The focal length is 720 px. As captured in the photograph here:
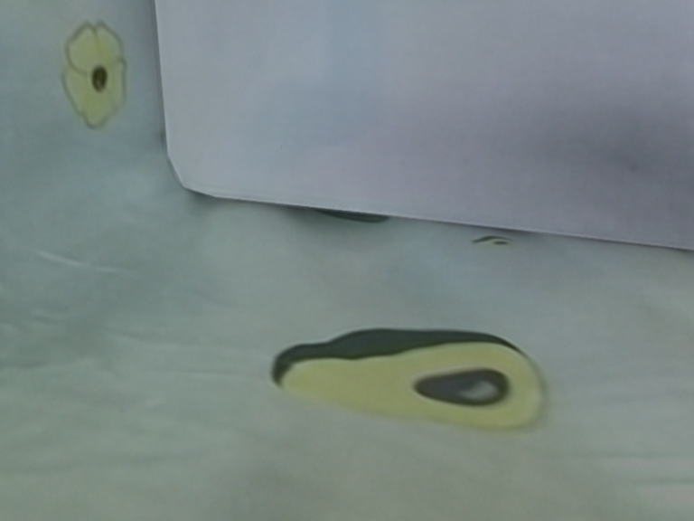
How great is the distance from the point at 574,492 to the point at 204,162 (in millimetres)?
329

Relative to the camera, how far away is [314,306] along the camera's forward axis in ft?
1.029

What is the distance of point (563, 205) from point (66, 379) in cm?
27.0

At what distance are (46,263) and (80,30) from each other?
0.455ft

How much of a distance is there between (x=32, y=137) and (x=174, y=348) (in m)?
0.152

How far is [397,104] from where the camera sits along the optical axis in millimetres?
406

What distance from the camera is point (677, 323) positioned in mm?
289

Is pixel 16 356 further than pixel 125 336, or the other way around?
pixel 125 336

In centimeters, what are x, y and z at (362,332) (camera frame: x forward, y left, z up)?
(29.0, -0.6, -2.9)

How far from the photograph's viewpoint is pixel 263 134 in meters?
0.439

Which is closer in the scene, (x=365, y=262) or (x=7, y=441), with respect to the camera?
(x=7, y=441)

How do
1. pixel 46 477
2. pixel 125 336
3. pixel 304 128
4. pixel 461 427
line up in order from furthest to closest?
pixel 304 128, pixel 125 336, pixel 461 427, pixel 46 477

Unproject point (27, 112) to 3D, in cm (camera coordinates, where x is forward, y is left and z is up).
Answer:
(35.3, 15.6, 7.2)

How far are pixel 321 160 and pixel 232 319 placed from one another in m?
0.160

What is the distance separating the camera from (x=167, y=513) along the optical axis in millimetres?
179

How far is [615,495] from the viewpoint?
195 mm

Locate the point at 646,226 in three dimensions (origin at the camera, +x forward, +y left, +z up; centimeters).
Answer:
(38.5, -16.0, 1.8)

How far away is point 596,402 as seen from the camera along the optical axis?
0.239m

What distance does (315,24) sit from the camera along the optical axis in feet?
1.327

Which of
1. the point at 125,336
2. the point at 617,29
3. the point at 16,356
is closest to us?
the point at 16,356

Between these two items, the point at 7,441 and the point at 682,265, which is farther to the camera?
the point at 682,265

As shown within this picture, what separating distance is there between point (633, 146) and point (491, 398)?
0.194 metres

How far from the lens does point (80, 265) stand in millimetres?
333
